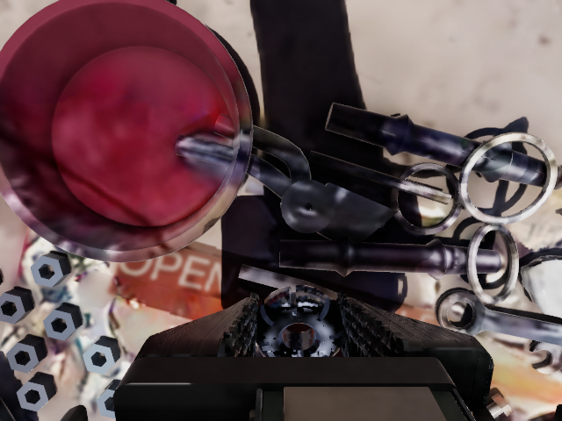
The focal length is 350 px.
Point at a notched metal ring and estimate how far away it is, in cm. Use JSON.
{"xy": [282, 341], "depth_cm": 14.9}
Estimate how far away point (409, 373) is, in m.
0.073
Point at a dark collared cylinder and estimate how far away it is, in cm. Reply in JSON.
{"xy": [406, 137], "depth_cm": 17.5}
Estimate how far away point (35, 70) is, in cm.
17.1
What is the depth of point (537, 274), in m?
0.189
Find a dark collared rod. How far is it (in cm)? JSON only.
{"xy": [343, 253], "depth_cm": 18.0}
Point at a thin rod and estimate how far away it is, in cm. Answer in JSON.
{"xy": [381, 176], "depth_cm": 18.9}
